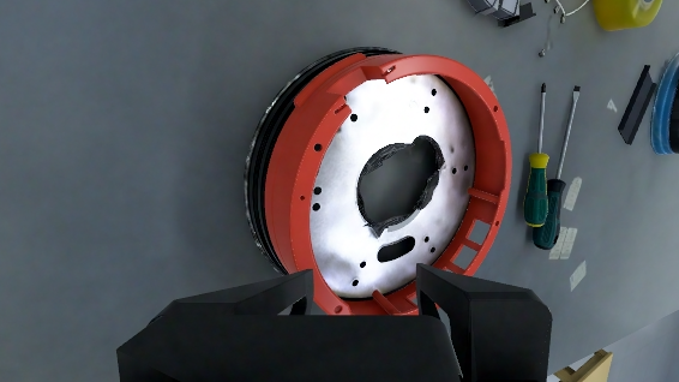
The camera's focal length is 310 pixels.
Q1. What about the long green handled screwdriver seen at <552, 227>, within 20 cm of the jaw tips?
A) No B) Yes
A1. A)

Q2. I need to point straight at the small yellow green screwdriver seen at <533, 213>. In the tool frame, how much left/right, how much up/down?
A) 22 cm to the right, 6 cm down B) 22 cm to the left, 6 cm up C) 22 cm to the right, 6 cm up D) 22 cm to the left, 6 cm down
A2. A)

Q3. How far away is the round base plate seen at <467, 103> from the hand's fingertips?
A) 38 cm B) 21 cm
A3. B)

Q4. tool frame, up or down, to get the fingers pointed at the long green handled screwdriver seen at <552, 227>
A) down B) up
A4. A)

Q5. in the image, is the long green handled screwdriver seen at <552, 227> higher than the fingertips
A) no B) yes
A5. B)

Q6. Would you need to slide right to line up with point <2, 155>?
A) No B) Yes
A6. A)

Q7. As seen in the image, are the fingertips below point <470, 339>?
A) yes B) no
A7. B)

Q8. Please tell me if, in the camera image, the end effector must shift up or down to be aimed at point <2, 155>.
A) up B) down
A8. A)

